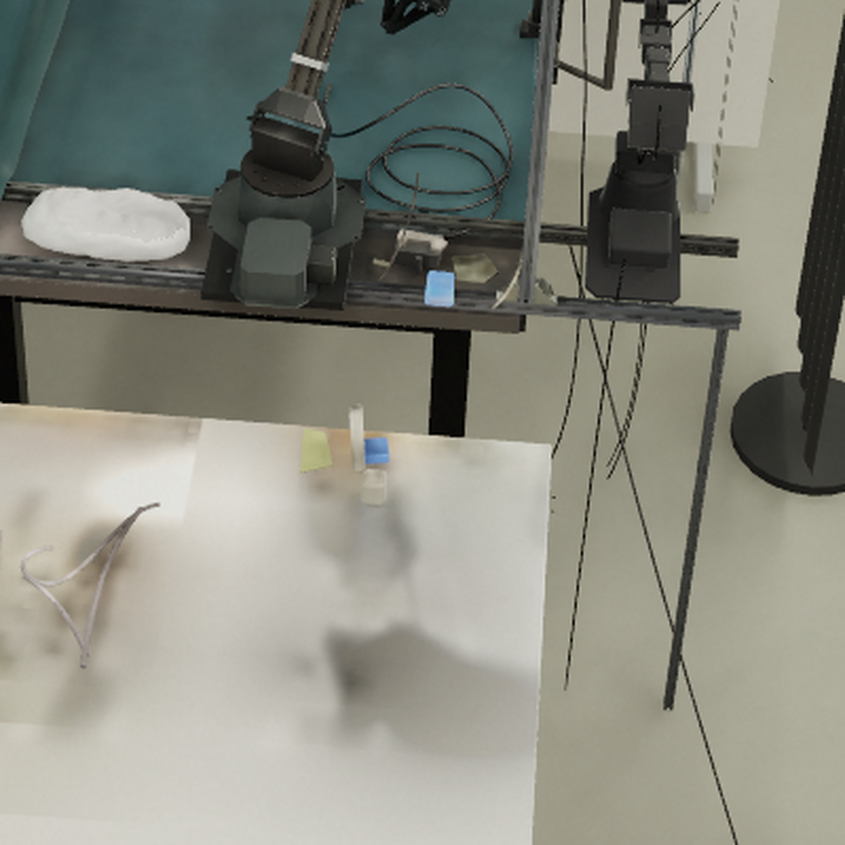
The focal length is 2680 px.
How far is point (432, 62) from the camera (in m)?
3.919
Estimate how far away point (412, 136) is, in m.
3.777
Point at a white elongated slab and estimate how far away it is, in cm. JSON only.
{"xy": [144, 220], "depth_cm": 350.6}
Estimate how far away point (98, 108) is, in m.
3.776
